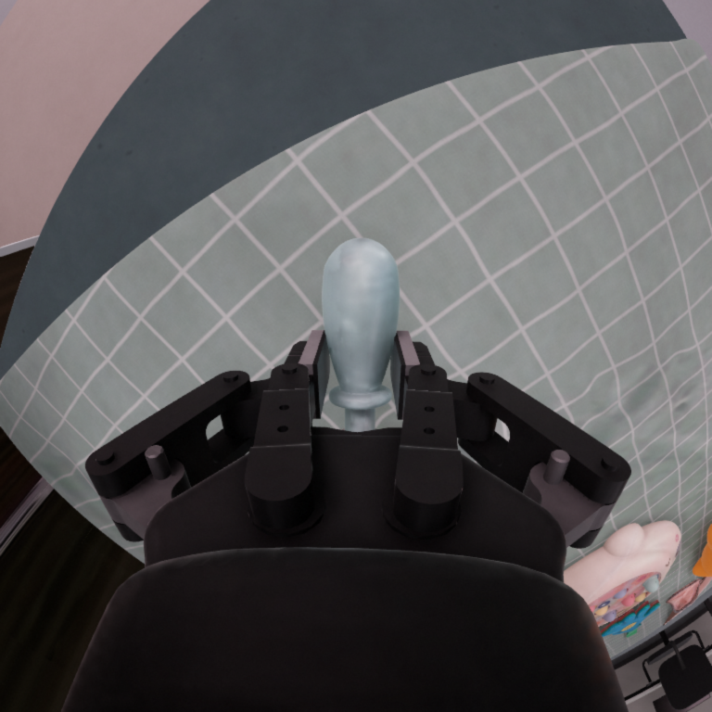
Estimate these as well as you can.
**Question:** Next: the pink cloth at (678, 599) or pixel (379, 272), which is closer to the camera?
**Answer:** Pixel (379, 272)

**Question:** how much farther is the blue hand clapper at (631, 616) compared to pixel (597, 591)
**Answer:** 0.118 m

**Question:** Estimate, in the real 3D scene, the distance from the pink cloth at (678, 599) to the blue hand clapper at (631, 616).
**Answer:** 0.181 m

**Question:** For pixel (349, 260) and pixel (570, 610), whose distance to the camera is larger?
**Answer:** Pixel (349, 260)

**Question:** In terms of distance to the camera, which is greater: pixel (174, 474) or pixel (457, 485)?
**Answer:** Pixel (174, 474)

**Question:** the depth at pixel (354, 476)?
**Answer:** 0.073 m

**Question:** What is the direct line distance between pixel (349, 260) and pixel (457, 485)?
**Answer:** 0.097 m

